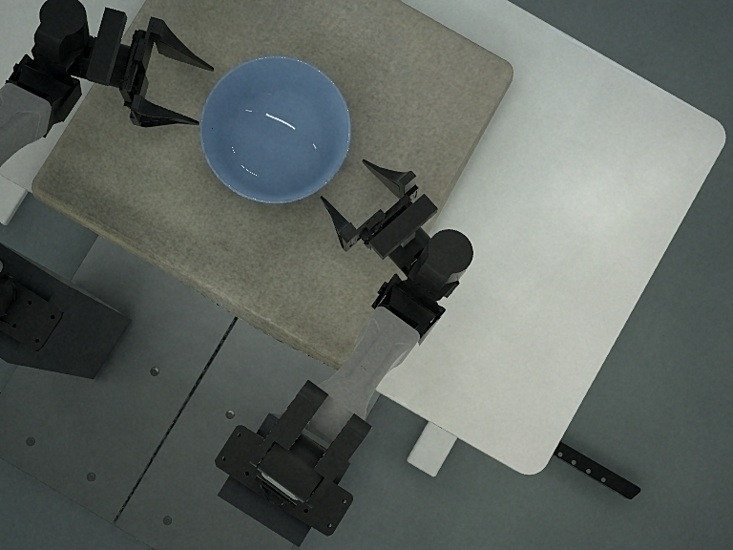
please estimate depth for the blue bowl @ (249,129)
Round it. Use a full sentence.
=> The camera sees the blue bowl @ (249,129) at a depth of 1.7m.
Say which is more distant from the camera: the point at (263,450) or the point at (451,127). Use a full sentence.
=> Comparing how far the point at (263,450) and the point at (451,127) are from the camera, the farther is the point at (451,127).
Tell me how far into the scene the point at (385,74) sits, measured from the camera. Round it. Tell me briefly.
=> The depth of the point at (385,74) is 1.8m.
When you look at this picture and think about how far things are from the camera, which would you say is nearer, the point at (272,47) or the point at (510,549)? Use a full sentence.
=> In the depth comparison of the point at (272,47) and the point at (510,549), the closer one is the point at (272,47).
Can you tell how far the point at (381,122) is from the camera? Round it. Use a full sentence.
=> The point at (381,122) has a depth from the camera of 1.7m.
